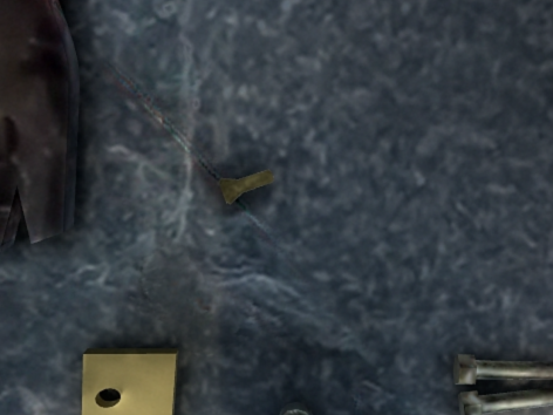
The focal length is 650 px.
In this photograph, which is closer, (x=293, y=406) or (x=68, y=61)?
(x=68, y=61)

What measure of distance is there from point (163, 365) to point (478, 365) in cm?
9.5

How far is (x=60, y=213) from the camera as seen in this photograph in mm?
186

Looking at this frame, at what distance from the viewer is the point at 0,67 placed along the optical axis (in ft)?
0.587

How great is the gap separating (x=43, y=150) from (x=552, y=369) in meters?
0.162

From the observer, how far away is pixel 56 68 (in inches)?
7.03

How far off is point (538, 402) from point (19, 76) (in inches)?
6.98

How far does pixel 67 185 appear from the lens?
0.186 meters

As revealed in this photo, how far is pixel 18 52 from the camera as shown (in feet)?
0.584

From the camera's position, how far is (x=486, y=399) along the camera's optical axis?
0.197 metres

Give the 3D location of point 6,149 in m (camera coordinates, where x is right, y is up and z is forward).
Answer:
(-0.074, 0.016, 0.183)

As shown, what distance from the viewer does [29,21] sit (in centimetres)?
17.7

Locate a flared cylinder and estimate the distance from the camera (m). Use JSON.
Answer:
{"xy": [265, 176], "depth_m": 0.187}

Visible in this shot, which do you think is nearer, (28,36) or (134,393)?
(28,36)

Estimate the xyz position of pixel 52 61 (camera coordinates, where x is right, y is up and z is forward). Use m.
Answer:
(-0.060, 0.039, 0.178)

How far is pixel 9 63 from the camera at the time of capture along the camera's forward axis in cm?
17.9

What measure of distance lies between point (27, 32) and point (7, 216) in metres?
0.050
